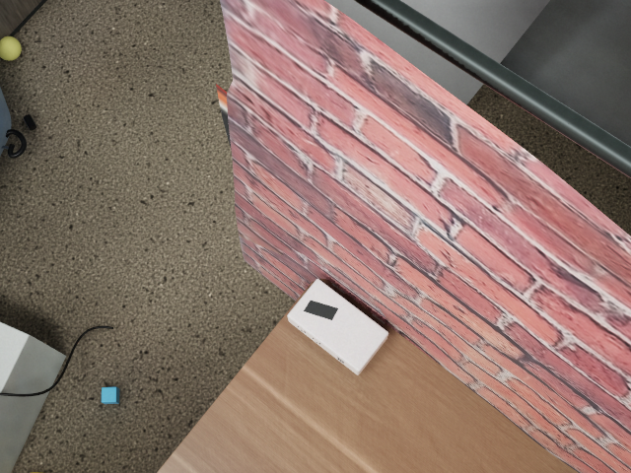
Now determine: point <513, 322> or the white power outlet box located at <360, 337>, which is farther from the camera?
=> white power outlet box located at <360, 337>
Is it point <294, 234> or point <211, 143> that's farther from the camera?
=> point <211, 143>
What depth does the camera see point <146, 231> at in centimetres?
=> 247
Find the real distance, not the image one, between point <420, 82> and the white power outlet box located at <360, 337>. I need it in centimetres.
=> 74
